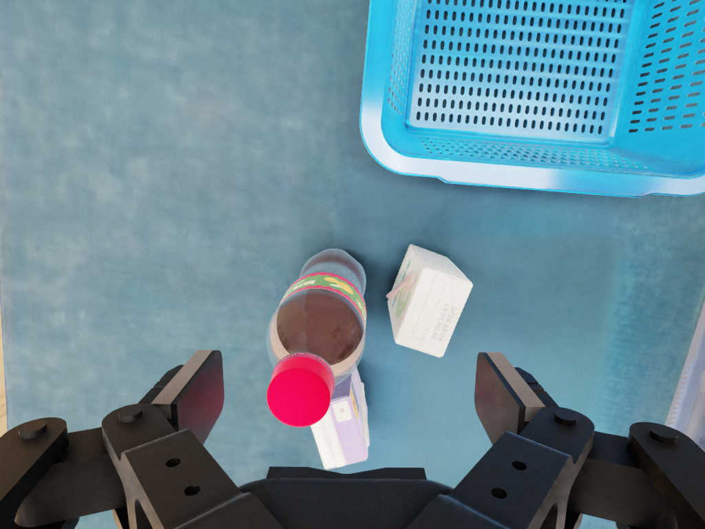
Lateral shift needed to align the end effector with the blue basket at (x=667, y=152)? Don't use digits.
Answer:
Right: twenty-five centimetres
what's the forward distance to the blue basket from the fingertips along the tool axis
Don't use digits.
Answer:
Twenty-one centimetres
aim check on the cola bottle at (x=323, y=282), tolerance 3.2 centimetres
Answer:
Yes
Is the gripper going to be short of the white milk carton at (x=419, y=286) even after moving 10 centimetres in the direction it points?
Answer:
Yes
